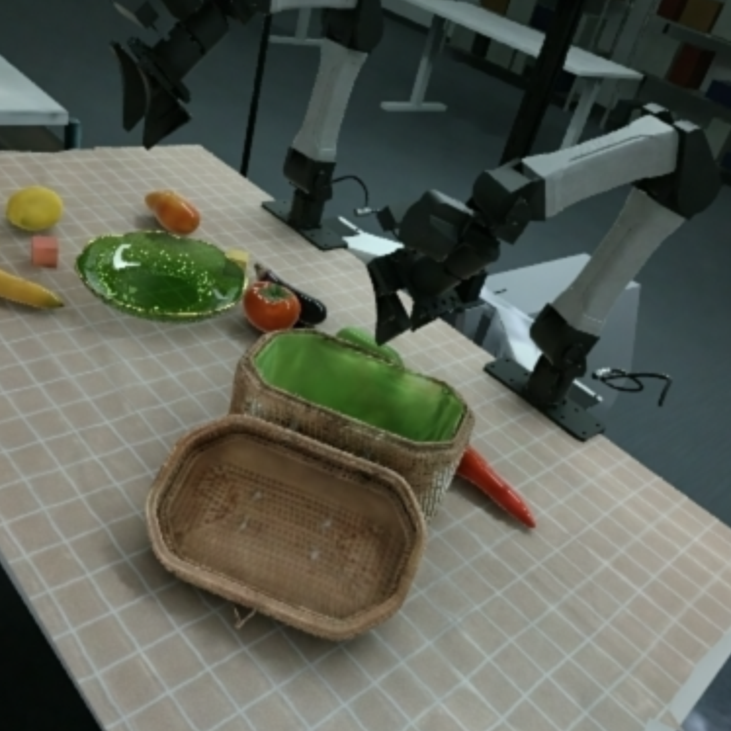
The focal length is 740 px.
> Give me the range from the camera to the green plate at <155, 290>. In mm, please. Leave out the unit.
1119
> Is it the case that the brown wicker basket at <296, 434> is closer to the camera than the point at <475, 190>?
Yes.
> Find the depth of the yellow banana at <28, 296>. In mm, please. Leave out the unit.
997
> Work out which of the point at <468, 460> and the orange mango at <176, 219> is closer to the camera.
point at <468, 460>
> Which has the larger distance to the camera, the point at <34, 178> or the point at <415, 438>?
point at <34, 178>
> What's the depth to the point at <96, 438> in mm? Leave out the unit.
840
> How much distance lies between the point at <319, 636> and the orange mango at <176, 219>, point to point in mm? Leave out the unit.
804
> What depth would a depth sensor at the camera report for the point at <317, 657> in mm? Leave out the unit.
678
